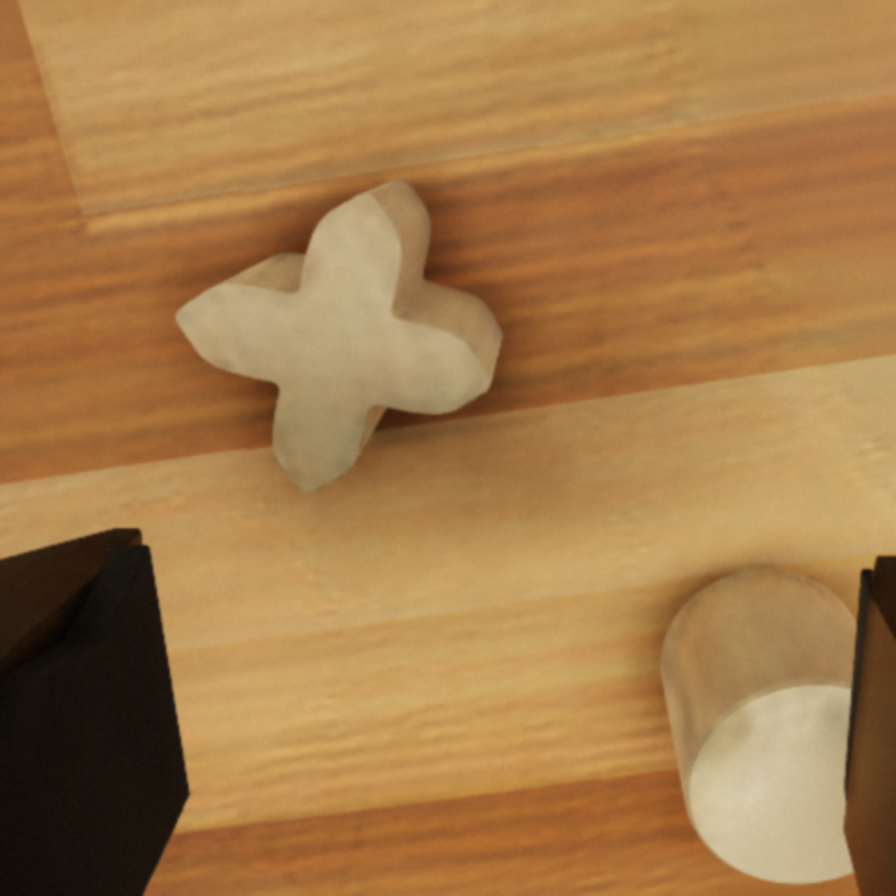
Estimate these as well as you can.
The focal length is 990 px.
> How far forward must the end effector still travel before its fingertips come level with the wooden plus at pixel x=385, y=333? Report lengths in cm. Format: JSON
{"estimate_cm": 3.5}
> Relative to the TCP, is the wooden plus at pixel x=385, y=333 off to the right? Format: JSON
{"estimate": false}
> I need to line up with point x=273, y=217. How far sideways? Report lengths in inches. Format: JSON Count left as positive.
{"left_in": 1.3}
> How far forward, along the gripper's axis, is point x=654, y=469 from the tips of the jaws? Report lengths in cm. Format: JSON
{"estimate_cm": 6.0}
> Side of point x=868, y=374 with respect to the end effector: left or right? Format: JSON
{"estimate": "right"}
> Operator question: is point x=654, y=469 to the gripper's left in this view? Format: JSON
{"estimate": false}
